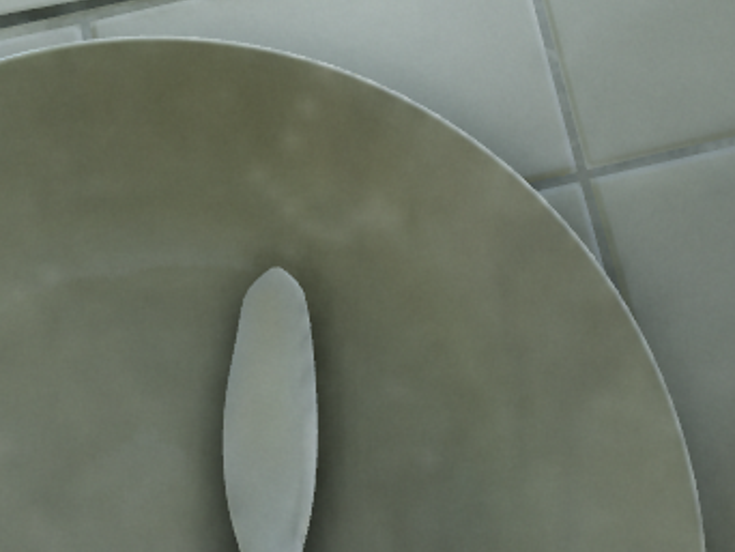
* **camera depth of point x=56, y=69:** 0.174 m
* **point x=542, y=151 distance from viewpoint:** 0.211 m
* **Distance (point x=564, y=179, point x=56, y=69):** 0.119 m
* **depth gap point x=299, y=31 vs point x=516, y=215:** 0.030 m
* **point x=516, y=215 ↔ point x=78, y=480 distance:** 0.110 m
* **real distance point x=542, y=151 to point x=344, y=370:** 0.071 m
